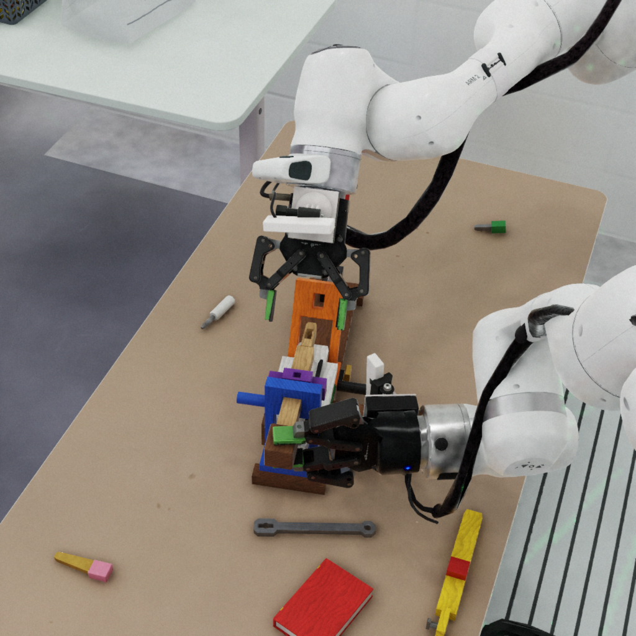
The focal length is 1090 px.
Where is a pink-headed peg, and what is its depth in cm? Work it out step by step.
Location: (101, 569)
Endpoints: (54, 559), (111, 573)
Size in the image = √((111 - 54)² + (573 - 559)²) = 59 px
Physical size ≈ 7.4 cm
Depth = focal length · physical size / size in the image = 1090 · 7.4 / 59 = 136.7 cm
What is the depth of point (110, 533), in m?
1.354
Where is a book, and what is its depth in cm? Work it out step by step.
Location: (325, 615)
Endpoints: (300, 588), (347, 627)
Size in the image = √((347 - 300)² + (627 - 588)²) = 61 px
Physical size ≈ 7.1 cm
Depth = focal length · physical size / size in the image = 1090 · 7.1 / 61 = 126.9 cm
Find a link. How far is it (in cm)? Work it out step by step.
Location: (268, 522)
Endpoints: (253, 527), (375, 528)
Size in the image = √((375 - 253)² + (528 - 527)²) = 122 px
Physical size ≈ 15.3 cm
Depth = focal length · physical size / size in the image = 1090 · 15.3 / 122 = 136.7 cm
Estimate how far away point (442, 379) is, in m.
1.560
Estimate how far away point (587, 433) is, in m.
1.671
